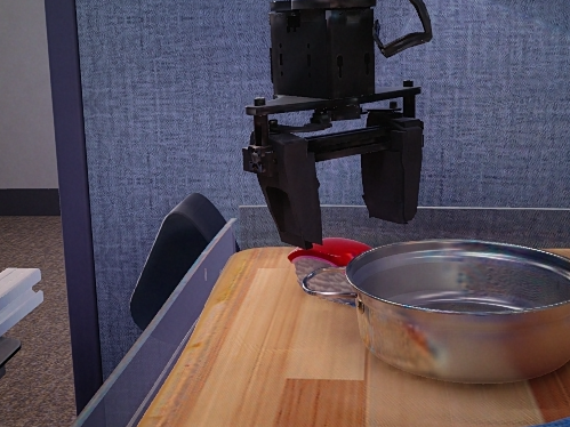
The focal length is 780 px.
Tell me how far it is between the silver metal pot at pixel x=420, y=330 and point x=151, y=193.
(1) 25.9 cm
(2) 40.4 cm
(1) 25.9 cm
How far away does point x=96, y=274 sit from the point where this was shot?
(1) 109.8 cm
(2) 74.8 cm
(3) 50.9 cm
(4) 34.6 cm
(3) 50.9 cm
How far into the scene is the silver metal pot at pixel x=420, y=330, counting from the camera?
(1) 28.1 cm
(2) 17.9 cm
(1) 28.1 cm
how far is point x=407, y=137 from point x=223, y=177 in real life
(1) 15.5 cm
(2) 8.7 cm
(1) 15.5 cm
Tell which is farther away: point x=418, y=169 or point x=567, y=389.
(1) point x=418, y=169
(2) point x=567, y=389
(1) point x=418, y=169
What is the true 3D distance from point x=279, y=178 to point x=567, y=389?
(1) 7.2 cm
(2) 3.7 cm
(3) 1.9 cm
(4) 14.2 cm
(4) 14.2 cm
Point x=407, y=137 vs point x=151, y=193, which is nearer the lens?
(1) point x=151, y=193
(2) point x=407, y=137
(2) point x=407, y=137
